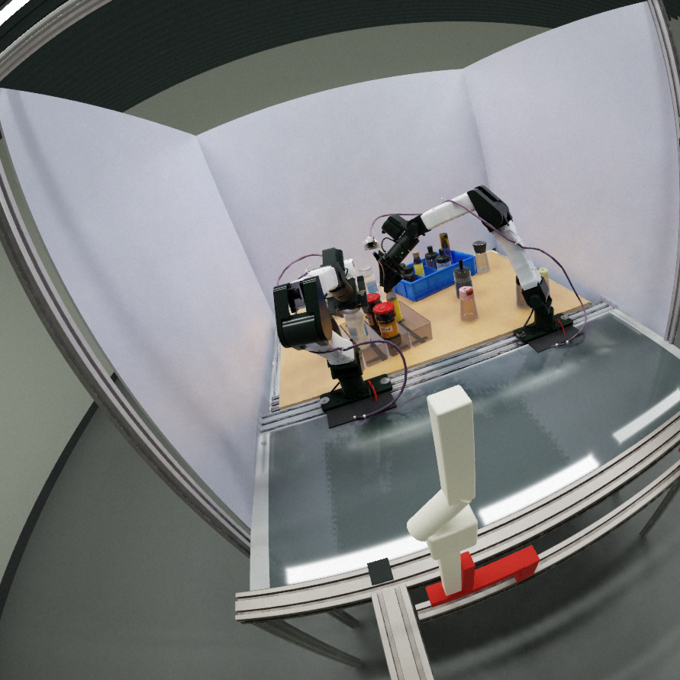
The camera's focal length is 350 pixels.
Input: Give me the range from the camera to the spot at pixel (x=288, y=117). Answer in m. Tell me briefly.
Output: Roughly 1.25 metres from the viewpoint.
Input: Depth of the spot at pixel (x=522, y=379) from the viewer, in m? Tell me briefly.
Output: 0.79 metres, roughly.
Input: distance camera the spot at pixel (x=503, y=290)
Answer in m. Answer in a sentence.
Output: I'd estimate 1.21 metres.
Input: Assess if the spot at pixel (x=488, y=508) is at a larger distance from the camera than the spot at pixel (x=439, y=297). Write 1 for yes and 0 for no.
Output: 0
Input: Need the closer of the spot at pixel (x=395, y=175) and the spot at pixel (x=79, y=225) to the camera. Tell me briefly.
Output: Closer: the spot at pixel (x=79, y=225)
